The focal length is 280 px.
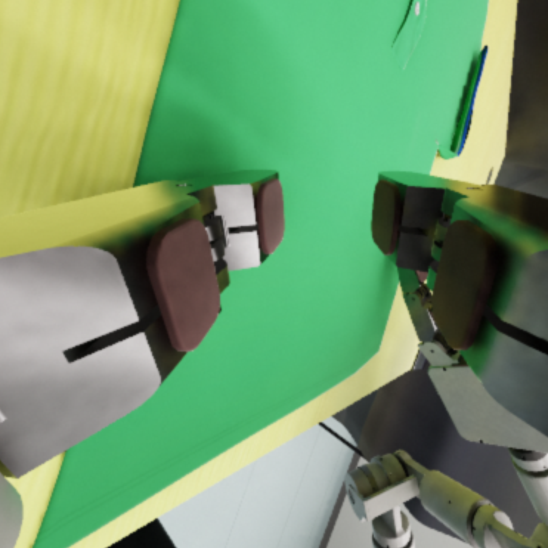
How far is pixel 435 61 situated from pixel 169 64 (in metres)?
0.31

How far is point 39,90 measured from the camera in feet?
0.37

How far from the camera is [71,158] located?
0.408 feet

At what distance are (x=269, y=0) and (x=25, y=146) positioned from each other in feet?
0.43

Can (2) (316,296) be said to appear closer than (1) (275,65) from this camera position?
No

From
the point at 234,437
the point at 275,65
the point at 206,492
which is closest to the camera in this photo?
the point at 275,65

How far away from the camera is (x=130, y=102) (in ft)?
0.43

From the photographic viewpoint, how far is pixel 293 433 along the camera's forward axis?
0.32 m

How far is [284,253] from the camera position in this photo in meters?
0.21

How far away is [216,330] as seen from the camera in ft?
0.63

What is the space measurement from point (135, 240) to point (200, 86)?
0.12 m

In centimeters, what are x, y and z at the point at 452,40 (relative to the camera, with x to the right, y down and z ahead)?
(22.0, -27.7, 29.3)

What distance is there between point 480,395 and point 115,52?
1.464 feet

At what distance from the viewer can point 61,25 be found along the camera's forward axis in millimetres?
112

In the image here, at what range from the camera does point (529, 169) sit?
816mm

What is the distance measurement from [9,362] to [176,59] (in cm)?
13.3

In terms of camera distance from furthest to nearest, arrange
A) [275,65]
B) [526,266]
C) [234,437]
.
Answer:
1. [234,437]
2. [275,65]
3. [526,266]

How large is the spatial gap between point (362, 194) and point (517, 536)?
51.7 centimetres

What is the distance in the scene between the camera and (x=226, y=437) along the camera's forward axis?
0.23m

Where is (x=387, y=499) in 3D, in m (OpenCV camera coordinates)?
(0.243, 0.461, 0.505)

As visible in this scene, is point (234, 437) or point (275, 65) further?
point (234, 437)

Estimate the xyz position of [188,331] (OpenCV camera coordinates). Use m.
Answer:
(-0.017, 0.014, 0.069)

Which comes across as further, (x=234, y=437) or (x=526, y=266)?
(x=234, y=437)
